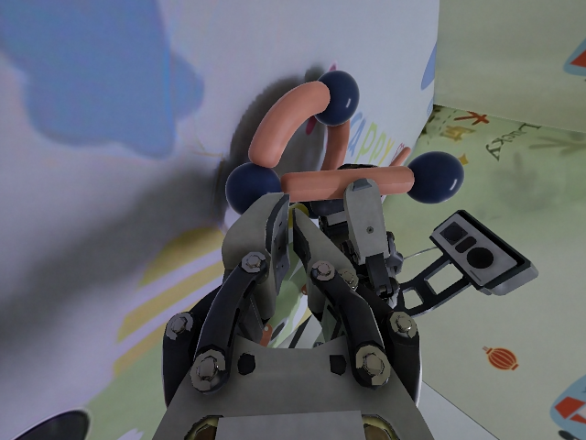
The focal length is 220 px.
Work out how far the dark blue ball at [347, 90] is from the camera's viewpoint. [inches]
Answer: The dark blue ball at [347, 90] sits about 5.6 in away.
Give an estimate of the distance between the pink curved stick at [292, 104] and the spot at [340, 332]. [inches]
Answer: That's roughly 4.5 in.
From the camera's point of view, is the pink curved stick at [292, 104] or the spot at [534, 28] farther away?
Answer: It's the spot at [534, 28].
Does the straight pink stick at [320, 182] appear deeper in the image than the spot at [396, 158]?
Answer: No
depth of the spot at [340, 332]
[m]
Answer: About 0.073 m from the camera.
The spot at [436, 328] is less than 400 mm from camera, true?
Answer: No
